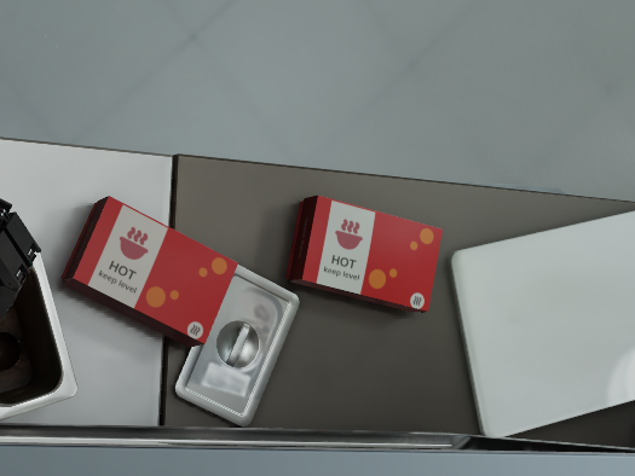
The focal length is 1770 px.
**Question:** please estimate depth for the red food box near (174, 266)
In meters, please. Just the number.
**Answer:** 2.05

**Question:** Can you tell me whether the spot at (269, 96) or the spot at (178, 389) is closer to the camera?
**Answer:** spot at (178, 389)

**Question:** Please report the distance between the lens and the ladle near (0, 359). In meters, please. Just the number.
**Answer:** 1.99

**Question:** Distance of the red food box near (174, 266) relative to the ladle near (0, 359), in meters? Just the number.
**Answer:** 0.23

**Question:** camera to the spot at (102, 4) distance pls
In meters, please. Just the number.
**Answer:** 2.92

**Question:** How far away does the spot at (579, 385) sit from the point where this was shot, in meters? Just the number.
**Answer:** 2.35

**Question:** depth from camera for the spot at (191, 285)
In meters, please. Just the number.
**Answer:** 2.06

